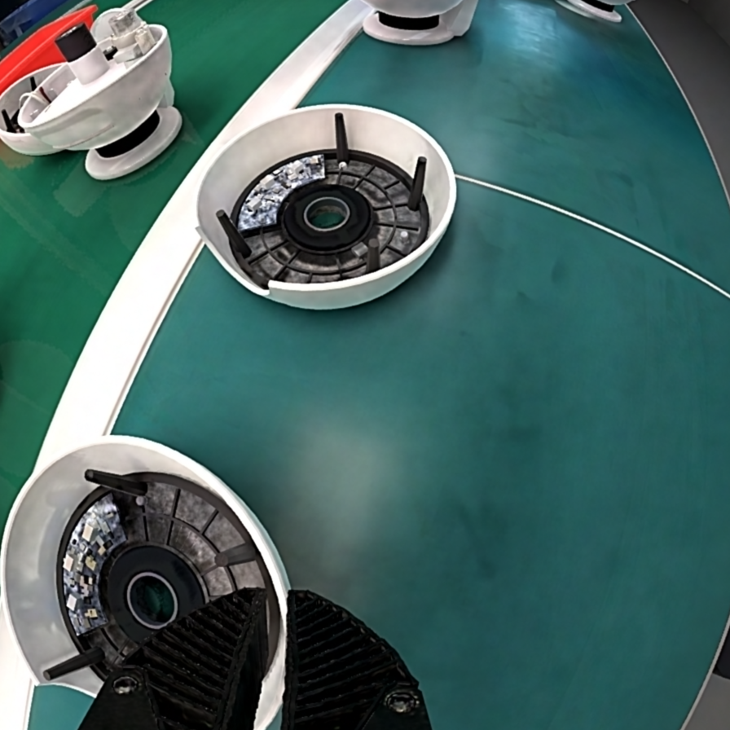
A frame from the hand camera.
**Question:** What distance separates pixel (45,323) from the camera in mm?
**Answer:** 189

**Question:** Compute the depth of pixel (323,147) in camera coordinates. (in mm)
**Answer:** 201

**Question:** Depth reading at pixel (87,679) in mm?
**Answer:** 93

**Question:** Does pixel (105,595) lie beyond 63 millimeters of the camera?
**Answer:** yes

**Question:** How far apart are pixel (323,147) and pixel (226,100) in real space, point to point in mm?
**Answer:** 130

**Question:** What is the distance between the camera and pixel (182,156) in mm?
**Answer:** 229

